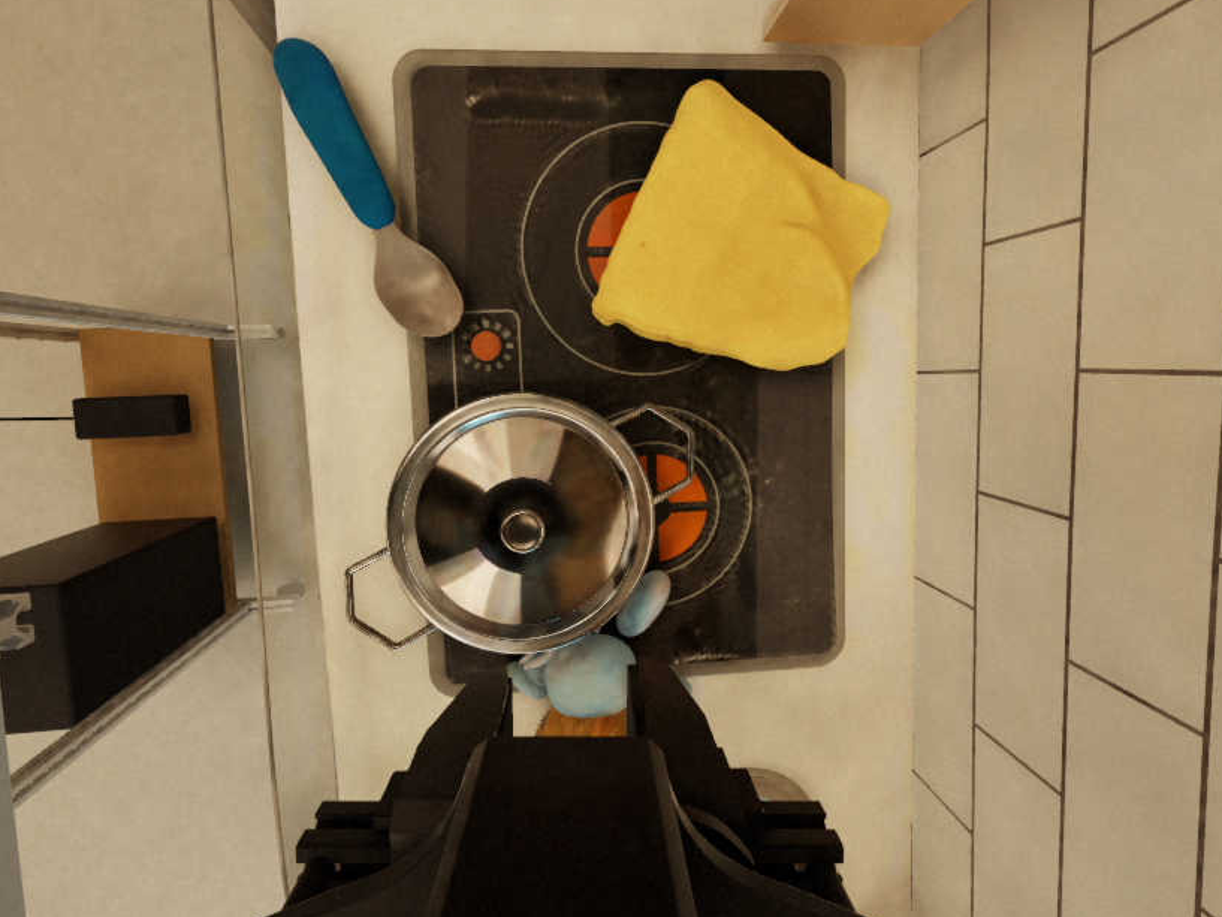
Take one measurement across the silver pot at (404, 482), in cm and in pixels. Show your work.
True size ≈ 10.2 cm
Opposite edges: (400, 464), (636, 587)
Size in the image = √((636 − 400)² + (587 − 464)²) = 266 px
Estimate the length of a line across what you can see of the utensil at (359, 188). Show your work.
True size ≈ 13.1 cm
Opposite edges: (277, 43), (442, 335)
Size in the image = √((442 − 277)² + (335 − 43)²) = 335 px
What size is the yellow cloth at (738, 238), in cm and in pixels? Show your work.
True size ≈ 9.4 cm
Opposite edges: (637, 193), (850, 288)
Size in the image = √((850 − 637)² + (288 − 193)²) = 233 px
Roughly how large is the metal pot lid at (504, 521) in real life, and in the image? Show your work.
True size ≈ 8.3 cm
Opposite edges: (414, 521), (628, 521)
Size in the image = 628 − 414 = 214 px
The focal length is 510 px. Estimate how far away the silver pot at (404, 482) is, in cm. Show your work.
Distance from the camera = focal length × true size ÷ size in the image = 510 × 10.2 ÷ 266 = 19.6 cm
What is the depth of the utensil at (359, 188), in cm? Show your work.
Distance from the camera = focal length × true size ÷ size in the image = 510 × 13.1 ÷ 335 = 19.9 cm
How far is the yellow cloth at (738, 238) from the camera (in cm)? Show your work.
Distance from the camera = focal length × true size ÷ size in the image = 510 × 9.4 ÷ 233 = 20.6 cm
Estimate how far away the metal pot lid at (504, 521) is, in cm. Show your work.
Distance from the camera = focal length × true size ÷ size in the image = 510 × 8.3 ÷ 214 = 19.8 cm
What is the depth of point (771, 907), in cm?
7.5
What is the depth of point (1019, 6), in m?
0.18
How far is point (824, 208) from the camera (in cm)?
21.8
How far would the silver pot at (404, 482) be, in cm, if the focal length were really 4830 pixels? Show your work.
Distance from the camera = focal length × true size ÷ size in the image = 4830 × 10.2 ÷ 266 = 185.2 cm
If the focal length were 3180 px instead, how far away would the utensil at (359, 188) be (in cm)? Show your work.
Distance from the camera = focal length × true size ÷ size in the image = 3180 × 13.1 ÷ 335 = 124.4 cm
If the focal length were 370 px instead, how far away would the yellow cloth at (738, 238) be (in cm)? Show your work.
Distance from the camera = focal length × true size ÷ size in the image = 370 × 9.4 ÷ 233 = 14.9 cm
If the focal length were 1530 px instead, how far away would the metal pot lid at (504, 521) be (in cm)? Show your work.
Distance from the camera = focal length × true size ÷ size in the image = 1530 × 8.3 ÷ 214 = 59.3 cm
